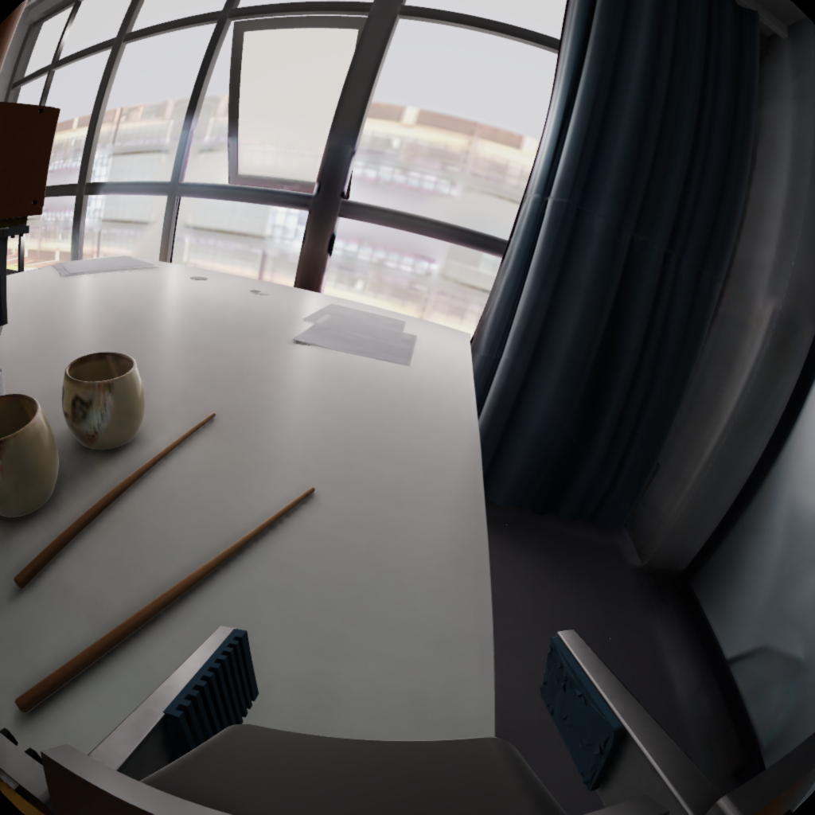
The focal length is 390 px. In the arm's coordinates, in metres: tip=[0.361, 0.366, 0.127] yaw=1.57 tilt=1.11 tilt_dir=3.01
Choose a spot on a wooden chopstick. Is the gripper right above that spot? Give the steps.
Wooden chopstick: at (64, 675)
Going straight down, the gripper lands at: (350, 747)
Error right in the picture ≈ -0.137 m
Error up in the picture ≈ -0.014 m (measured in the arm's xy plane; from this camera angle, the point appears above the landing spot)
Picture right, in the arm's axes = (cos(yaw), sin(yaw)) = (cos(1.57), sin(1.57)) = (0.001, 1.000)
Picture up, in the arm's axes = (-sin(yaw), cos(yaw)) = (-1.000, 0.001)
Move = error right × picture right + error up × picture up = -0.137 × (0.001, 1.000) + (-0.014) × (-1.000, 0.001) = (0.014, -0.137) m
Target = tip + move = (0.361, 0.366) + (0.014, -0.137) = (0.375, 0.229) m
Distance to move = √(0.014² + (-0.137)²) = 0.138 m
Lined up (within 0.02 m)? 0.138 ≥ 0.02, so no
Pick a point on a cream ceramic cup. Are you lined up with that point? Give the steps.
Cream ceramic cup: at (115, 413)
Going straight down, the gripper lands at: (350, 747)
Error right in the picture ≈ -0.211 m
Error up in the picture ≈ 0.163 m
Picture right, in the arm's axes = (cos(yaw), sin(yaw)) = (cos(1.57), sin(1.57)) = (0.001, 1.000)
Picture up, in the arm's axes = (-sin(yaw), cos(yaw)) = (-1.000, 0.001)
Move = error right × picture right + error up × picture up = -0.211 × (0.001, 1.000) + 0.163 × (-1.000, 0.001) = (-0.163, -0.211) m
Target = tip + move = (0.361, 0.366) + (-0.163, -0.211) = (0.198, 0.155) m
Distance to move = √((-0.163)² + (-0.211)²) = 0.267 m
Lined up (within 0.02 m)? 0.267 ≥ 0.02, so no
